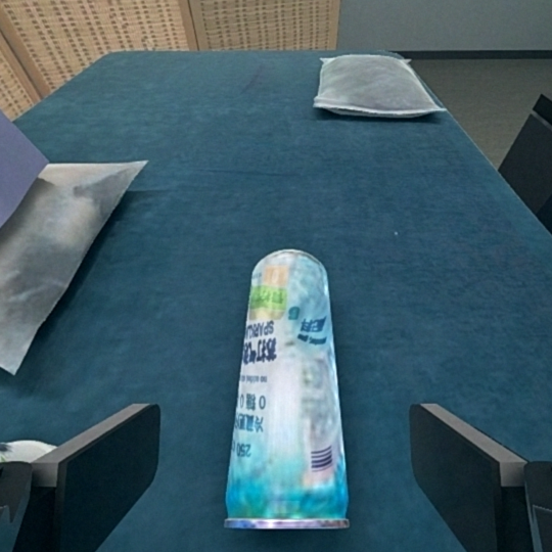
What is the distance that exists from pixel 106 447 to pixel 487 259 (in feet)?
0.99

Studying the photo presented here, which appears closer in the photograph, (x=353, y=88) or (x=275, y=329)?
(x=275, y=329)

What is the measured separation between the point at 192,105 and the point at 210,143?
14.6 centimetres

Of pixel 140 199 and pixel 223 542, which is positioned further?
pixel 140 199

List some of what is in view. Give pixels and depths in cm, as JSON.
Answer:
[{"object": "light blue drink can", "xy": [301, 487], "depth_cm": 11.2}]

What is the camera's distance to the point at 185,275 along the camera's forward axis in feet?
0.85

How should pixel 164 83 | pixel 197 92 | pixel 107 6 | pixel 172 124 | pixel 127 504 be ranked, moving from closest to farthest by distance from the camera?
pixel 127 504
pixel 172 124
pixel 197 92
pixel 164 83
pixel 107 6

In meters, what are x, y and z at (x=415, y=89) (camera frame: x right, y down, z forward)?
(0.228, -0.304, 0.463)

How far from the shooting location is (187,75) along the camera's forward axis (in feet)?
2.01

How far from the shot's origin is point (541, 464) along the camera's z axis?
0.154ft

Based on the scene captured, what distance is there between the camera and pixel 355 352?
20.4cm

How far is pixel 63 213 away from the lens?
258 mm

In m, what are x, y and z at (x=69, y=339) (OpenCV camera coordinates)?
(-0.151, 0.047, 0.223)

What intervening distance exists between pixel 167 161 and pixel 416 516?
0.42m

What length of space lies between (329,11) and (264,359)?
1.41 m

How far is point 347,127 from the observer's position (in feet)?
1.43

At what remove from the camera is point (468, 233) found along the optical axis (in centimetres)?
27.6

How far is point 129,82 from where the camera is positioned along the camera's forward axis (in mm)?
591
